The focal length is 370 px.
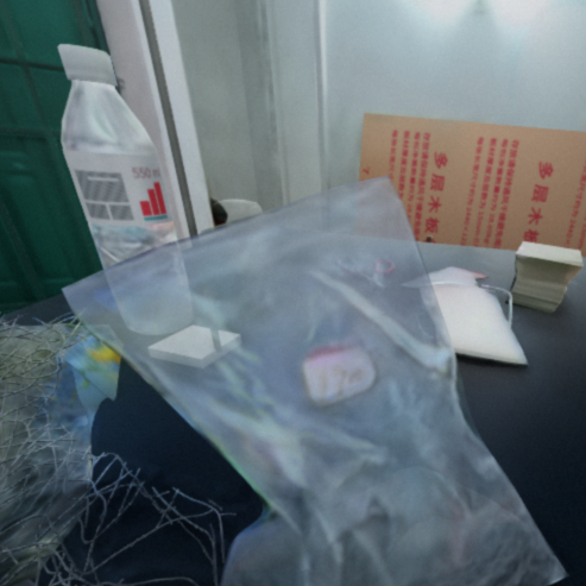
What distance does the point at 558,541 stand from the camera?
0.142 meters

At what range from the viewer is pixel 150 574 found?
0.175 meters

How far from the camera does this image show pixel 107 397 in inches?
13.05

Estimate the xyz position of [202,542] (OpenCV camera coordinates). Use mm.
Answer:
(-43, 132, 187)

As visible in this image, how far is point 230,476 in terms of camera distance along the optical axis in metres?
0.230

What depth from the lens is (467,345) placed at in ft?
1.137

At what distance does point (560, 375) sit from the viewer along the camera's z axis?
29.6 centimetres

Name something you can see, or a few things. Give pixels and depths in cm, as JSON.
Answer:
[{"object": "white face mask", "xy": [481, 312], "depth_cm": 40.0}, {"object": "clear water bottle", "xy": [114, 183], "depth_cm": 39.1}]

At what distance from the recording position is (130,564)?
0.183m

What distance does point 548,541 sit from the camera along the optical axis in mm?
143

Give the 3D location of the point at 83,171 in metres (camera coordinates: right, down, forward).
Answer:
(-0.143, -0.075, 0.392)
